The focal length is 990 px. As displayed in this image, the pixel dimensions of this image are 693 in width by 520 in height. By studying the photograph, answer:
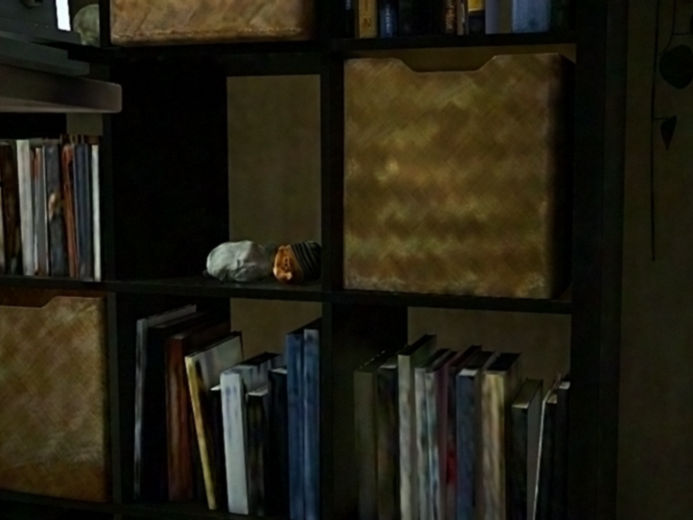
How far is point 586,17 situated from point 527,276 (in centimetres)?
34.2

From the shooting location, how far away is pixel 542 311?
1.30m

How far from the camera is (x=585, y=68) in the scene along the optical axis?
1.25 meters

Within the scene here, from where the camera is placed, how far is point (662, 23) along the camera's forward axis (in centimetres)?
159.2

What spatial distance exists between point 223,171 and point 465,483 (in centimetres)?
77.1

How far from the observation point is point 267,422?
58.94 inches

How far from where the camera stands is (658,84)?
1.60 meters

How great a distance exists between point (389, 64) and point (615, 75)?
32.7 cm

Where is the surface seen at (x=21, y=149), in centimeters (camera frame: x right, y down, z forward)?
(-51.3, -17.4, 157.5)

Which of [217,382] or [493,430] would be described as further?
[217,382]

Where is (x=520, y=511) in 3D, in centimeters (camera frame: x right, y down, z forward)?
(24.1, 34.9, 136.1)

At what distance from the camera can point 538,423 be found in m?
1.46

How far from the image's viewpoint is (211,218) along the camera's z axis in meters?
1.80

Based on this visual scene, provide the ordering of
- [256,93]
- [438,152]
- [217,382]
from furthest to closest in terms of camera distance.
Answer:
[256,93]
[217,382]
[438,152]

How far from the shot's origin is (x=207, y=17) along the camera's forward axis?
138.5 centimetres

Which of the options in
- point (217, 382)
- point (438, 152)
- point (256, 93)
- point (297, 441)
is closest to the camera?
point (438, 152)

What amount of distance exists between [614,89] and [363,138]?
358 mm

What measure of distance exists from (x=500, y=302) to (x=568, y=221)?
17.0 cm

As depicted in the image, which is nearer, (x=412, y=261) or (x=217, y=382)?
(x=412, y=261)

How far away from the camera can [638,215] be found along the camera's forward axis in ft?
5.37

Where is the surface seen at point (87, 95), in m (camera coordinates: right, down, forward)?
(-0.222, -0.141, 0.854)

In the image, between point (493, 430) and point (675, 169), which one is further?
point (675, 169)

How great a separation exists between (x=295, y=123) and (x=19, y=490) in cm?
78.9
